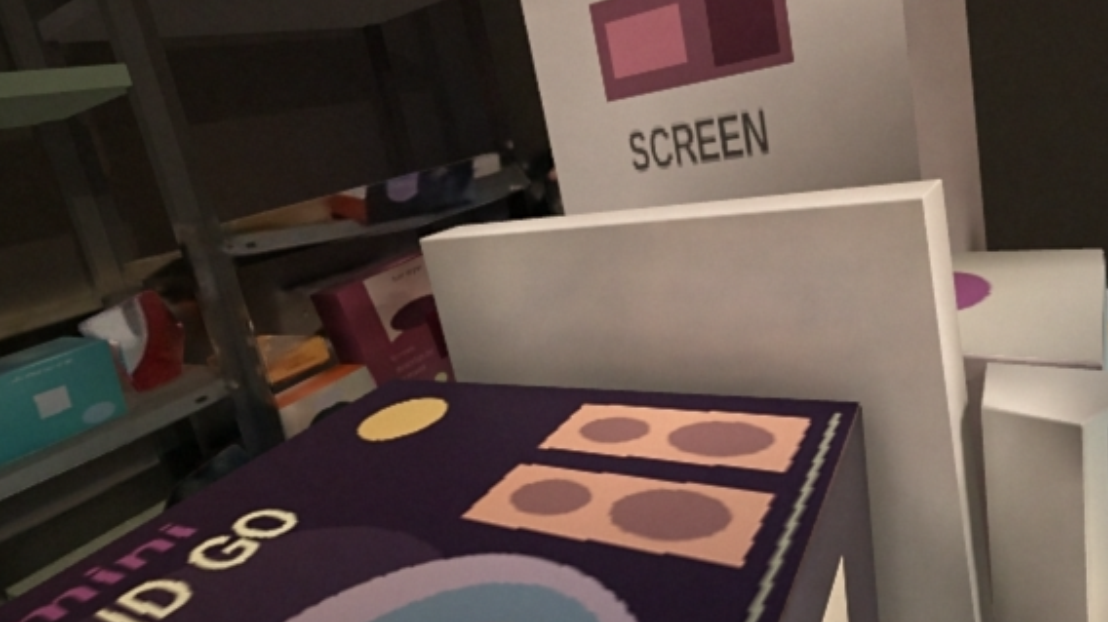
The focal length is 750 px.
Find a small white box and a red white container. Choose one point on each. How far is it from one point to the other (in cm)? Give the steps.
Small white box: at (1075, 531), depth ≈ 13.8 cm
Red white container: at (141, 326), depth ≈ 121.5 cm
Difference in the image plane ≈ 84.7 cm
Depth difference = 121.5 − 13.8 = 107.7 cm
Total distance = √(difference in the image plane² + depth difference²) = √(84.7² + 107.7²) = 137.0 cm
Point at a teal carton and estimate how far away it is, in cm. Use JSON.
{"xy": [73, 402], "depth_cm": 107.4}
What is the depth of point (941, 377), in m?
0.144
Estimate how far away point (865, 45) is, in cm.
32.6
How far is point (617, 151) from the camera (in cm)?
40.9
